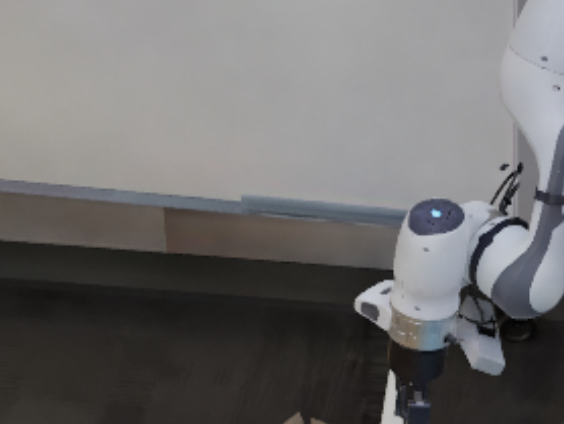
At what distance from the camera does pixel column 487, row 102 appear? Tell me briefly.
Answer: Estimated at 4.69 m.
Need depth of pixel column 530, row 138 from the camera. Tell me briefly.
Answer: Approximately 3.56 m.
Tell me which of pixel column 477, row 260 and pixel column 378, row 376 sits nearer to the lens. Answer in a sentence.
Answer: It's pixel column 477, row 260.
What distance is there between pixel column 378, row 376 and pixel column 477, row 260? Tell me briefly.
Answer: roughly 1.66 m
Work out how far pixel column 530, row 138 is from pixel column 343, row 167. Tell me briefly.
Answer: Just about 1.27 m.
